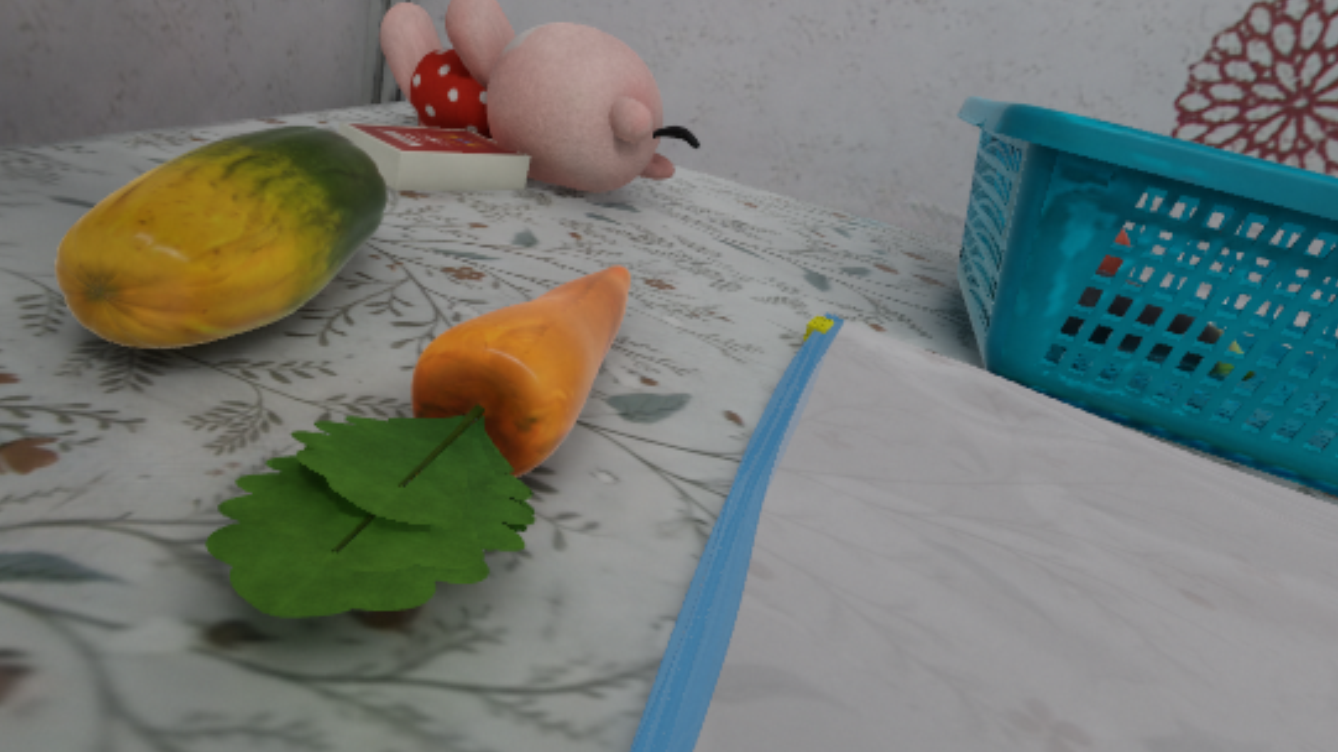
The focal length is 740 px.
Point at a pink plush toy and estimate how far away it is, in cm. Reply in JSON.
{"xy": [587, 100], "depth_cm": 40.3}
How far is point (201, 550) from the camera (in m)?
0.136
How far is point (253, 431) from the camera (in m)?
0.171
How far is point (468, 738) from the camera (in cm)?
11.5
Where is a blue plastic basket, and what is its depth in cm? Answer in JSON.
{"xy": [1297, 399], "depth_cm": 27.4}
